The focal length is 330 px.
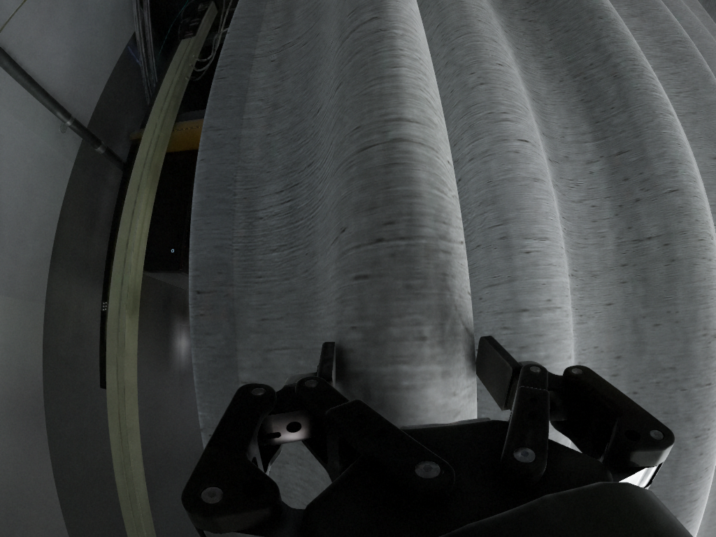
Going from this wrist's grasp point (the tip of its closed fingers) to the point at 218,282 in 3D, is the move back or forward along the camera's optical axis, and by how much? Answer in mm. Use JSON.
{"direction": "forward", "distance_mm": 74}

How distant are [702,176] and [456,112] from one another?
17.06 inches

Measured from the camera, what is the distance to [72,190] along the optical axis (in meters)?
0.81

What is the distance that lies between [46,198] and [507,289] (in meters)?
1.21

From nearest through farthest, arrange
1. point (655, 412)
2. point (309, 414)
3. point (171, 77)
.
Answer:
point (309, 414) → point (655, 412) → point (171, 77)

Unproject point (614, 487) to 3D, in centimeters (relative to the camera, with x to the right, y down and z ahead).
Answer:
(3.9, 3.4, 3.2)

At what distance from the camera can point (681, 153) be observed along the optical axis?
214 millimetres

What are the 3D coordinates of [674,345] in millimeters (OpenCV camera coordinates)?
(298, 72, 204)

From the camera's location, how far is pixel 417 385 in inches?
4.88

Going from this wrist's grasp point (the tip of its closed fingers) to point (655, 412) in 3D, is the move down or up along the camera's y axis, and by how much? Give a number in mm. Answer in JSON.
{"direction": "down", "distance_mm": 97}

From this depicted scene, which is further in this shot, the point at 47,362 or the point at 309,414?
the point at 47,362

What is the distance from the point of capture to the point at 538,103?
317mm

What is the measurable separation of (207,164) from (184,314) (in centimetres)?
175.6

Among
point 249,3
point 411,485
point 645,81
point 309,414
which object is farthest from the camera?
point 249,3

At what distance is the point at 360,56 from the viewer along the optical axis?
16.1 centimetres

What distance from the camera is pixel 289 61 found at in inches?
10.68

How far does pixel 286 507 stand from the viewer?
0.215ft

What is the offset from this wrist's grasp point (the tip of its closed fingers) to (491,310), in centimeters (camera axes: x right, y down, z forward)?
(7.8, -1.1, 7.2)

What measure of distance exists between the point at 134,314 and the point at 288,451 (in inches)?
34.91

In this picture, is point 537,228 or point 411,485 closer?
point 411,485

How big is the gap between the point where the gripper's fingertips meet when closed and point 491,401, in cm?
11.5

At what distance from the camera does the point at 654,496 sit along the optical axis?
0.104ft

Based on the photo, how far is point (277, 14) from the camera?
30.0 cm

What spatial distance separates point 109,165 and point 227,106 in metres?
1.17

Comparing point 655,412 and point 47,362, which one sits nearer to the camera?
point 655,412

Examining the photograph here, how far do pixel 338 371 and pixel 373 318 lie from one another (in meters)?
0.04

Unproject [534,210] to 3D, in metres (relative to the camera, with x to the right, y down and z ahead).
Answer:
(0.139, -0.045, 0.232)
